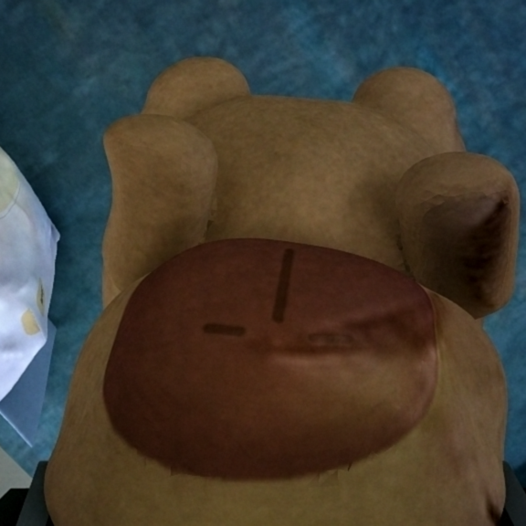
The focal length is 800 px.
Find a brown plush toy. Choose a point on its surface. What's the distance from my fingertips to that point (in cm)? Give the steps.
Where the fingertips would meet: at (270, 492), depth: about 16.1 cm
Brown plush toy: at (378, 282), depth: about 14.3 cm
Ahead = object depth - fingertip depth = 14.3 - 16.1 = -1.8 cm
Right of the fingertips: about 1.8 cm
Down from the fingertips: about -4.3 cm
Total distance = sqrt(ahead^2 + right^2 + down^2) = sqrt((-1.8)^2 + 1.8^2 + (-4.3)^2) = 5.0 cm
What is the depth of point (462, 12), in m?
0.447
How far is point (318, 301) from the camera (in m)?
0.137
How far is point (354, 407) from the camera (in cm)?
12.3
